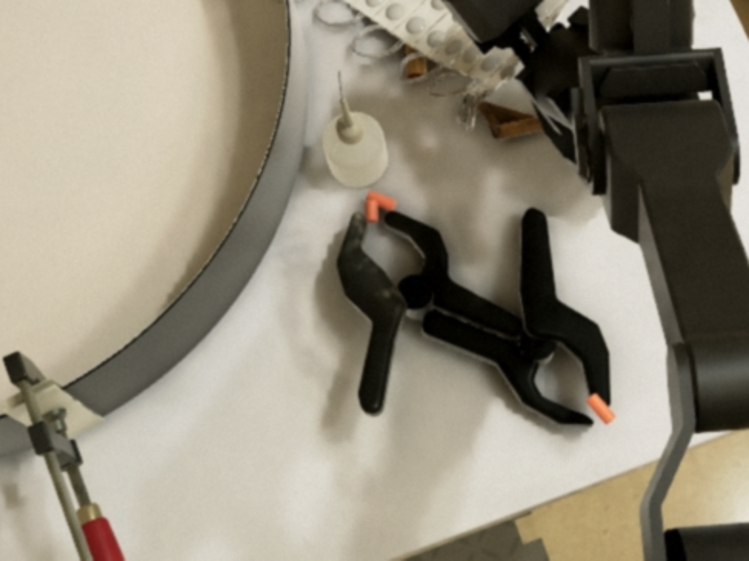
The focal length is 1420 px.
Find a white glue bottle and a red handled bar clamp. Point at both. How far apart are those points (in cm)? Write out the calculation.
White glue bottle: pixel (357, 162), depth ≈ 93.5 cm
Red handled bar clamp: pixel (53, 448), depth ≈ 78.9 cm
Offset in the image plane ≈ 22.4 cm
Depth offset = 93.5 - 78.9 = 14.6 cm
Distance = sqrt(offset in the image plane^2 + depth offset^2) = sqrt(22.4^2 + 14.6^2) = 26.7 cm
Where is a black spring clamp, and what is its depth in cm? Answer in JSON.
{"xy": [508, 358], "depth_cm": 91.5}
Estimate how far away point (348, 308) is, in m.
0.947
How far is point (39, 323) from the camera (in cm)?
94.0
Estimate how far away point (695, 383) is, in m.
0.561
